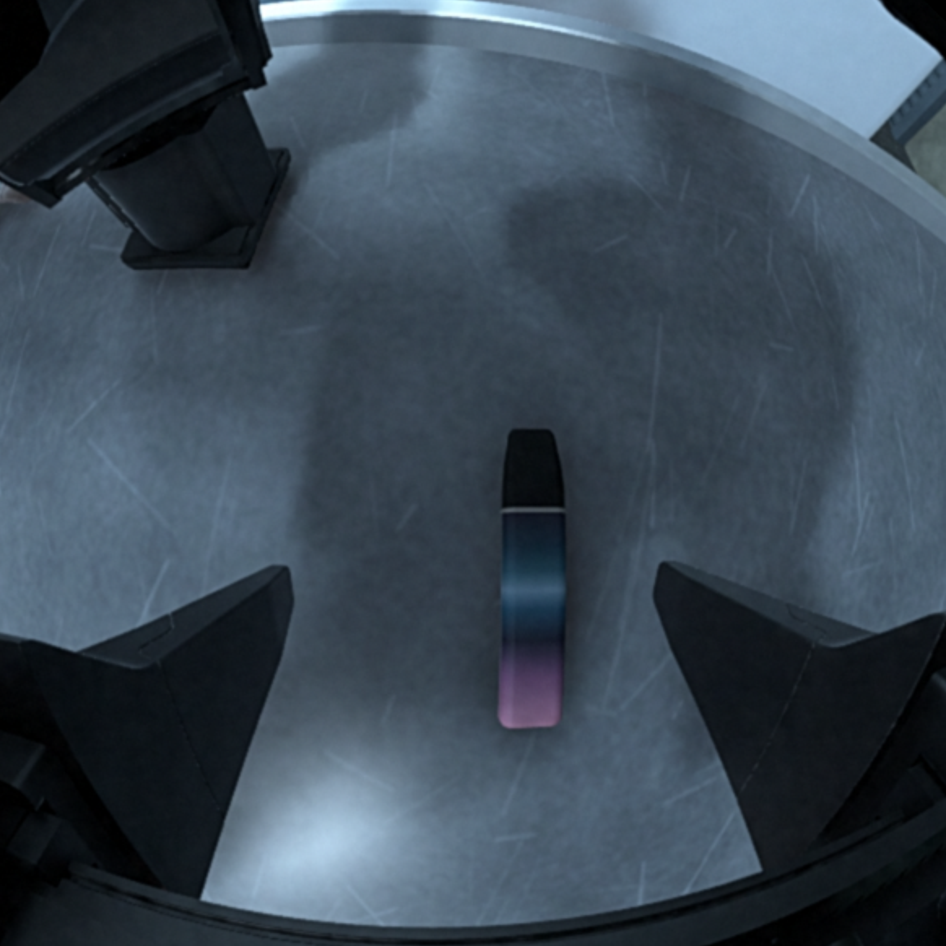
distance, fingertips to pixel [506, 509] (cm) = 4.9
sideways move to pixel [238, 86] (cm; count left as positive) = +7.1
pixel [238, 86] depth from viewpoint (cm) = 10.7
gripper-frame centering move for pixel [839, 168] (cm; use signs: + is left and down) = -24.9, -19.6
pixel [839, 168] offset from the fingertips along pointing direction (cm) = 14.8
